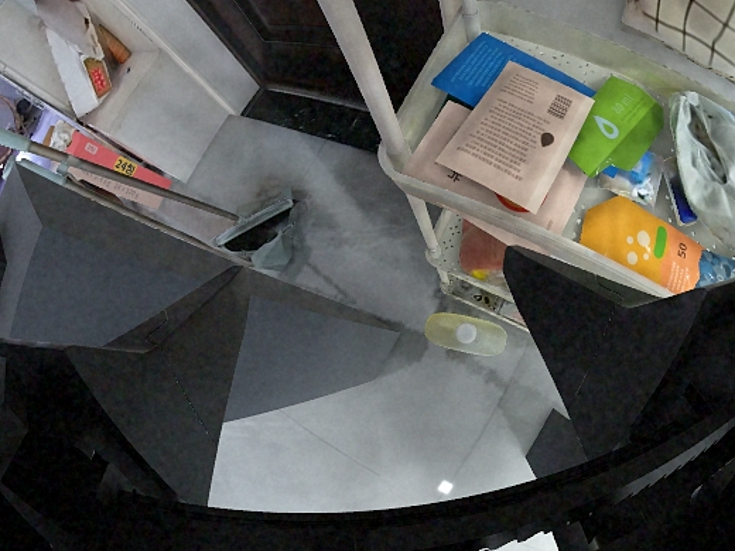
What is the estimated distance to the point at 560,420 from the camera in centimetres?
64.1

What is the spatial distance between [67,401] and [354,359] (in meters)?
0.588

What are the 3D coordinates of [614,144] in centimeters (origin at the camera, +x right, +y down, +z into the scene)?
(20.3, -10.3, 22.1)

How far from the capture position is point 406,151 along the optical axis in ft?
0.842

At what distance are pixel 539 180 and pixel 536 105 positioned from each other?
7.3cm

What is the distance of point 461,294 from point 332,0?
74.6 cm

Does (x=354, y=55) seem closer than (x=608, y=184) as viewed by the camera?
Yes

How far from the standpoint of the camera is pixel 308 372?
0.450 meters

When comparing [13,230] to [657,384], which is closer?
[657,384]

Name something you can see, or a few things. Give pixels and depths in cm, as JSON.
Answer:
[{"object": "grey bag", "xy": [730, 194], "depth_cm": 17.1}, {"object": "pale pink packet", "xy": [520, 157], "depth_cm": 22.6}, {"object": "blue packet", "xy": [482, 74], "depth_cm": 26.4}, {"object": "green pouch", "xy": [628, 137], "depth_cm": 21.9}]

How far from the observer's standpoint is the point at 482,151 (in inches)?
9.19

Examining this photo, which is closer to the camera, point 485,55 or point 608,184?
point 608,184

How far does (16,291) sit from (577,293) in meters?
0.218

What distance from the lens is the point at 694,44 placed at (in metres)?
0.169

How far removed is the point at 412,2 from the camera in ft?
1.702

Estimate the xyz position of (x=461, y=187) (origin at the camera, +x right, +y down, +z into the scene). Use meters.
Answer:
(0.072, -0.066, 0.252)

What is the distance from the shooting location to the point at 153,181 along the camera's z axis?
3.797ft

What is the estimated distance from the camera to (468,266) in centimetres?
53.3
